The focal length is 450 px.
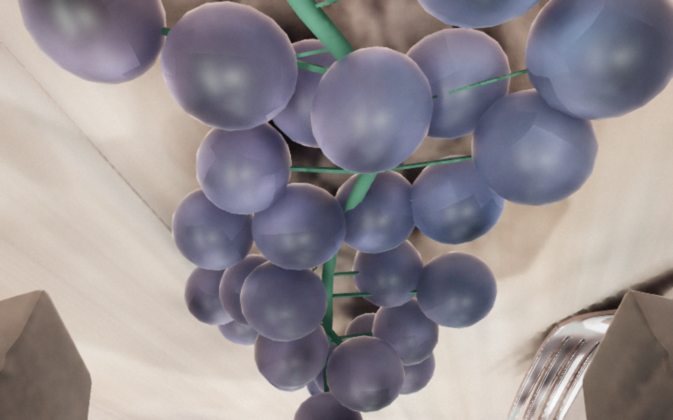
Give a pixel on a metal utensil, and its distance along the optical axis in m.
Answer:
(584, 334), 0.150 m

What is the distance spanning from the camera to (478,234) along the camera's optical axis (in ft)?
0.258

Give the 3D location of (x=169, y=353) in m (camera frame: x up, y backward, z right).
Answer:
(-0.053, -0.169, -0.062)

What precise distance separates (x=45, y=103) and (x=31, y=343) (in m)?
0.043

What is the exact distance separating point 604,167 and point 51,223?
12.9 cm

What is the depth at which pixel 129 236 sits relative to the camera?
0.115 meters

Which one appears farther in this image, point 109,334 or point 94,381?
point 94,381

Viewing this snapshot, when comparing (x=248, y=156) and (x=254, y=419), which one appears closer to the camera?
(x=248, y=156)

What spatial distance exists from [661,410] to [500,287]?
69 mm

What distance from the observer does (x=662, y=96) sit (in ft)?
0.274

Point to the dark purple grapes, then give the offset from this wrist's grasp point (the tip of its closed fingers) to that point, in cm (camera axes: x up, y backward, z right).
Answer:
(521,150), offset (3.0, 3.4, 2.4)

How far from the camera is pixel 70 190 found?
0.102 metres

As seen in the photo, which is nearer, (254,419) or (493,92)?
(493,92)

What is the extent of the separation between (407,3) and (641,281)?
0.112 meters

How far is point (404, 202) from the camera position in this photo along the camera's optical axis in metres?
0.081

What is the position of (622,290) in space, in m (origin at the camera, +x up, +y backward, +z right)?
(-0.024, -0.135, 0.085)

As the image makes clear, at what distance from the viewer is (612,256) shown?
0.122 meters

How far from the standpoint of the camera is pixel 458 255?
0.094m

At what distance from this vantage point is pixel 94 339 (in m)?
0.160
